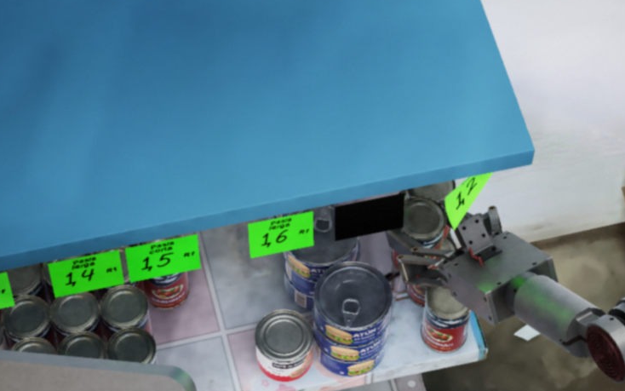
**Question:** Say how far the spot at pixel <603, 381> is from the spot at pixel <191, 161>. Report lengths in metres. Number only.
**Answer:** 1.18

**Question:** Work out how far the spot at pixel <532, 304> is from the camera's viewpoint. Report lengths in metres. Number only.
**Answer:** 1.70

**Question:** How much distance separates the camera from the spot at pixel <132, 13> (metres)? Number only.
**Answer:** 1.80

**Question:** Camera-to-spot at pixel <603, 381> range (metres)? Number only.
**Answer:** 2.70

**Question:** Measure the spot at pixel <532, 304> to the spot at pixel <426, 25>, straight line. Report lengths in metres. Number only.
**Answer:** 0.31

**Question:** how far away is the spot at pixel <426, 25> from the camera in this shot
Report lengths in metres. Number only.
**Answer:** 1.80

